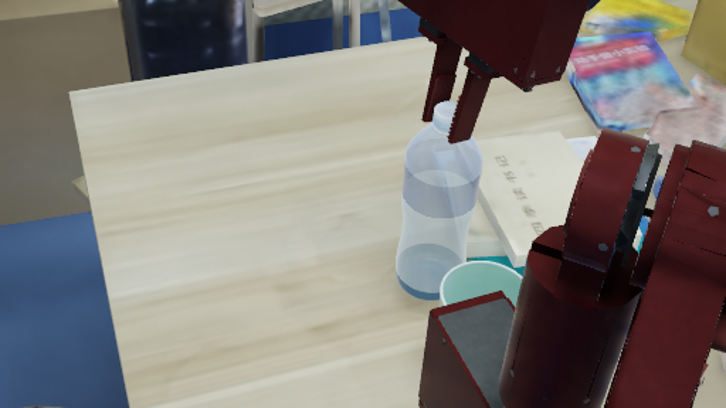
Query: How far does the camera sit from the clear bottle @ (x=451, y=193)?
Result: The clear bottle @ (x=451, y=193) sits about 0.773 m away.
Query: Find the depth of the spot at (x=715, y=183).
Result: The spot at (x=715, y=183) sits about 0.301 m away.
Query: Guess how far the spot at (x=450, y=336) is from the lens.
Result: It's roughly 0.462 m from the lens.
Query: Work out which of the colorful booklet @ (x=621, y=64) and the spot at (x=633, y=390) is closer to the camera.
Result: The spot at (x=633, y=390) is closer to the camera.
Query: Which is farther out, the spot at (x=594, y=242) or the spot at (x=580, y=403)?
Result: Farther: the spot at (x=580, y=403)
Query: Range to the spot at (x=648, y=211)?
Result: I'd estimate 0.329 m.
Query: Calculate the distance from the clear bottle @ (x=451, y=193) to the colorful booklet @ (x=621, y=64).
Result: Around 0.530 m, point to point.
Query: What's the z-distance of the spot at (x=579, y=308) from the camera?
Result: Somewhere near 0.342 m.
